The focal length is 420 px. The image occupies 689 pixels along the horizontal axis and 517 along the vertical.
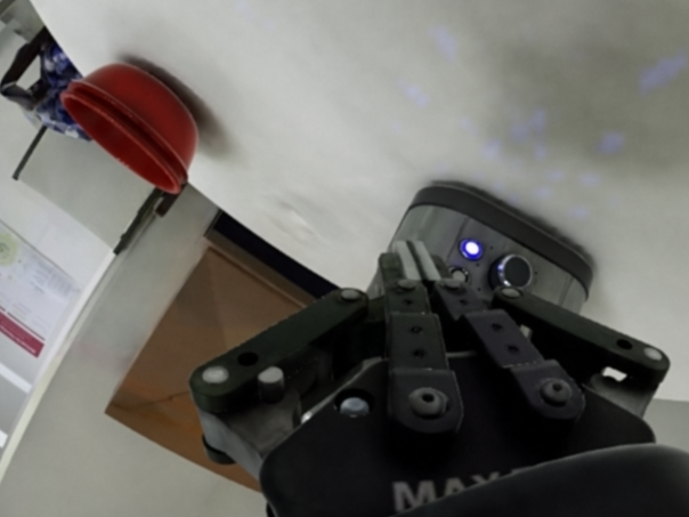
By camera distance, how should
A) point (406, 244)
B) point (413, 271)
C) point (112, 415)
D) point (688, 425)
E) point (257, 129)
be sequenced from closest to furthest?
1. point (413, 271)
2. point (406, 244)
3. point (257, 129)
4. point (688, 425)
5. point (112, 415)

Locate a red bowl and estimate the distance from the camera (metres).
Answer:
(165, 126), 0.331 metres

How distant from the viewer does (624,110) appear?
0.473ft

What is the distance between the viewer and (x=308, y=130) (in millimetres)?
307

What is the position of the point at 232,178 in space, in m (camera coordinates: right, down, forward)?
(-0.144, -0.102, 0.513)

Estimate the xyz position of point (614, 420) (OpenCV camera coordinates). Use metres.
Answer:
(0.059, 0.036, 0.073)

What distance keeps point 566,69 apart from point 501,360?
5.16 inches

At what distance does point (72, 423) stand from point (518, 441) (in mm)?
1545

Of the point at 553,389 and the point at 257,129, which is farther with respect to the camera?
the point at 257,129

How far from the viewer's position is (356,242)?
487 mm

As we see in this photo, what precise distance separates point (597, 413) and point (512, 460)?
2.6 cm

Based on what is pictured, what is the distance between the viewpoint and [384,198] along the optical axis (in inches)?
13.61

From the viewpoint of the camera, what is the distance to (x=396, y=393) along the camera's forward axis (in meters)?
0.074

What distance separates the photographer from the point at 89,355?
1.190m

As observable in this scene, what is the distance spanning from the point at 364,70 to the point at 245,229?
85.8cm

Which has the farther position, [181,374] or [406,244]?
[181,374]

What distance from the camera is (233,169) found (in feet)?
1.569

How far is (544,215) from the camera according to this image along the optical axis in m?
0.246
